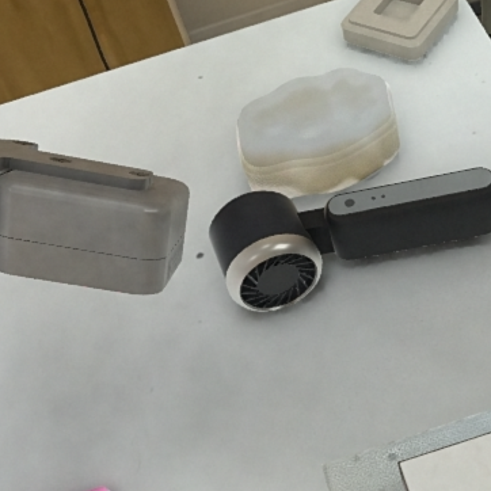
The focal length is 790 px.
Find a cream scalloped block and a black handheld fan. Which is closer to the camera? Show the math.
Cream scalloped block: at (288, 149), depth ≈ 50.8 cm
Black handheld fan: at (250, 244), depth ≈ 44.2 cm
Compare the depths: 44.2 < 50.8
Closer to the camera: black handheld fan
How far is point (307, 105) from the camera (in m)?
0.528
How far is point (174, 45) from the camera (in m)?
1.470
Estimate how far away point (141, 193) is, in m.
0.198
